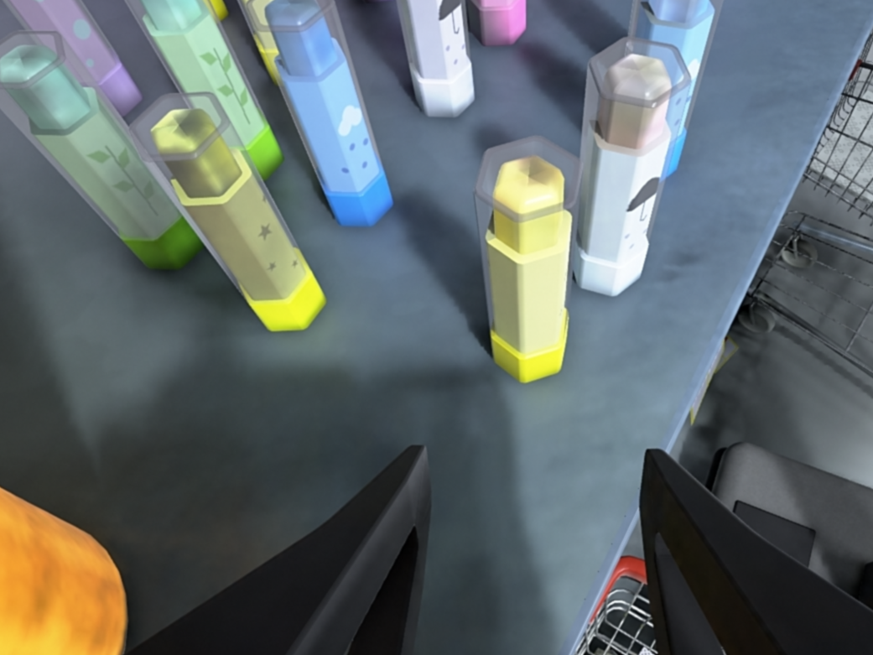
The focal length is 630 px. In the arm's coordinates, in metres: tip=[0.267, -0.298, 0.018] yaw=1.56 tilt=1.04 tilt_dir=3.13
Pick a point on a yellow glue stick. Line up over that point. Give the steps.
Yellow glue stick: pixel (217, 179)
Going straight down, the gripper lands at: (532, 537)
Gap right in the picture ≈ -0.071 m
Gap up in the picture ≈ 0.065 m
Picture right, in the arm's axes = (cos(yaw), sin(yaw)) = (cos(1.56), sin(1.56)) = (0.011, 1.000)
Picture up, in the arm's axes = (-sin(yaw), cos(yaw)) = (-1.000, 0.011)
Move = gap right × picture right + gap up × picture up = -0.071 × (0.011, 1.000) + 0.065 × (-1.000, 0.011) = (-0.066, -0.070) m
Target = tip + move = (0.267, -0.298) + (-0.066, -0.070) = (0.201, -0.368) m
Length of the move = √((-0.066)² + (-0.070)²) = 0.096 m
Already lined up (within 0.02 m)? 0.096 ≥ 0.02, so no
